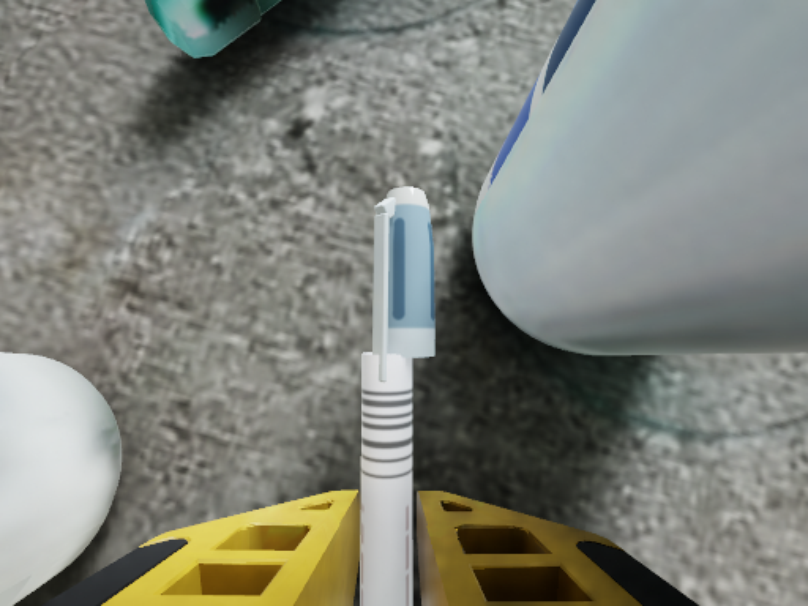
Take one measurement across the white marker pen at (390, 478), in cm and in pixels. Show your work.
Real size ≈ 1.0 cm
Opposite edges: (361, 478), (411, 478)
Apparent size = 411 - 361 = 50 px
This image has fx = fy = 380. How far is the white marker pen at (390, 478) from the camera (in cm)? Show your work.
Depth = focal length · real size / apparent size = 380 · 1.0 / 50 = 7.6 cm
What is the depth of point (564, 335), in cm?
9.6
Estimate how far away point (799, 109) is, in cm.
2.8
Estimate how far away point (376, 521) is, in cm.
7.5
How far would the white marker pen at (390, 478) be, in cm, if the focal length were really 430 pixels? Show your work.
Depth = focal length · real size / apparent size = 430 · 1.0 / 50 = 8.6 cm
